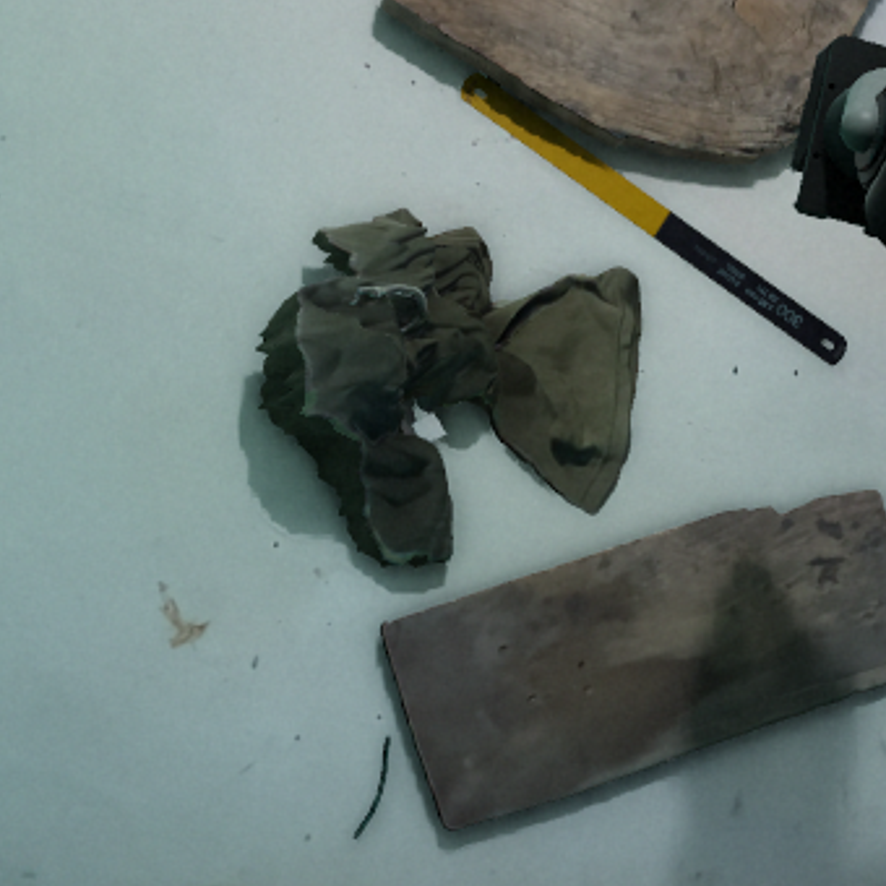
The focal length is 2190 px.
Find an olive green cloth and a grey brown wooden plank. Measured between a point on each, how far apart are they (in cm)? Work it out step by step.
Olive green cloth: pixel (431, 329), depth ≈ 144.0 cm
Grey brown wooden plank: pixel (715, 637), depth ≈ 150.0 cm
Difference across the image ≈ 28.5 cm
Depth difference = 150.0 − 144.0 = 6.0 cm
Straight-line distance = √(difference across the image² + depth difference²) = √(28.5² + 6.0²) = 29.1 cm
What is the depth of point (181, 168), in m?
1.494
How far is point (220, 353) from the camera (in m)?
1.484
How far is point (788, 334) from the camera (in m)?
1.539
